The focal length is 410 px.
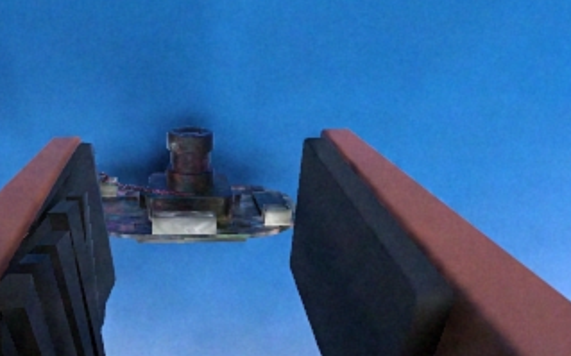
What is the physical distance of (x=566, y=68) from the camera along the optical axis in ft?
0.458

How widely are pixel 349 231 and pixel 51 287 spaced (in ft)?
0.104

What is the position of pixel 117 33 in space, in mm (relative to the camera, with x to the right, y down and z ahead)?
(-44, -36, 97)

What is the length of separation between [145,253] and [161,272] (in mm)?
20

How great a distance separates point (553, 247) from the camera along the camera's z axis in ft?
0.754

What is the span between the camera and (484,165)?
0.168 metres

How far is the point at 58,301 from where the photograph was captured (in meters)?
0.034

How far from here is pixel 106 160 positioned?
128 millimetres

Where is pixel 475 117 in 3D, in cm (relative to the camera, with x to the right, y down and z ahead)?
(5.5, -1.8, 14.8)

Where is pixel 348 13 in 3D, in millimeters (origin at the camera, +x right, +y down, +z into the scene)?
(12, -40, 110)

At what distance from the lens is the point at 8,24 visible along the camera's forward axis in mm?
88

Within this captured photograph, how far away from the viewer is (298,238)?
69mm

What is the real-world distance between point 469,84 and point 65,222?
0.414ft

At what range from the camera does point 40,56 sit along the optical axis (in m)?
0.096

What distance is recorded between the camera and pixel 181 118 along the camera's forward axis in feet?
0.400
